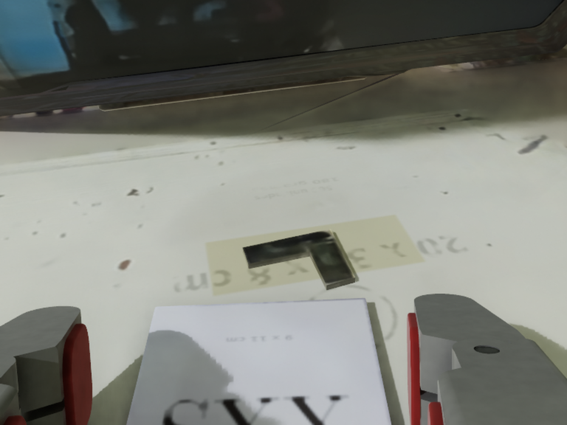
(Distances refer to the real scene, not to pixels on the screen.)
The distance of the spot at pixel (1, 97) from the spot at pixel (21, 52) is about 5.7 centimeters.
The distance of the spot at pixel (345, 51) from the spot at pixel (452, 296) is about 24.4 centimeters.
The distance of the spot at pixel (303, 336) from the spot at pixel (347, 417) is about 4.0 centimeters.
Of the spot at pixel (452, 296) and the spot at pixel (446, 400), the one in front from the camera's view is the spot at pixel (446, 400).
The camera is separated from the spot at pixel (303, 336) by 22.5 centimeters.
